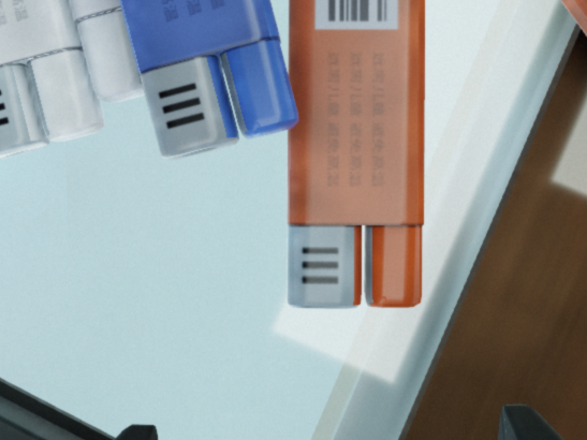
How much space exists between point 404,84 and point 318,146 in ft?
0.062

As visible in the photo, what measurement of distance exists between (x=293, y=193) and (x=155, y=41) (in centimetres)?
3.6

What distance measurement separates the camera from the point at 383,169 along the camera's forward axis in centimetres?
18.0

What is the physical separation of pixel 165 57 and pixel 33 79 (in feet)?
0.098

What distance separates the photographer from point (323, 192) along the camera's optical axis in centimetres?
18.0

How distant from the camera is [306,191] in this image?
18.0 cm

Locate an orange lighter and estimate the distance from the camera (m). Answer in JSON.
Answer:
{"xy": [345, 84], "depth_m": 0.180}

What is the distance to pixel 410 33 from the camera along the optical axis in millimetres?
179

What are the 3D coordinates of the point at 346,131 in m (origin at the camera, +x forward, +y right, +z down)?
(0.180, 0.009, -0.016)

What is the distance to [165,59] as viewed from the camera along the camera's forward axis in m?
0.169

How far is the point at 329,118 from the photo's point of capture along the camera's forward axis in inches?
7.08

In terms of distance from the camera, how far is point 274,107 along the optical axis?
0.554 ft

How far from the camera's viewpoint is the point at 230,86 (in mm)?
171

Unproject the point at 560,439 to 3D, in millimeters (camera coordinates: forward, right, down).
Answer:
(96, 25, 21)
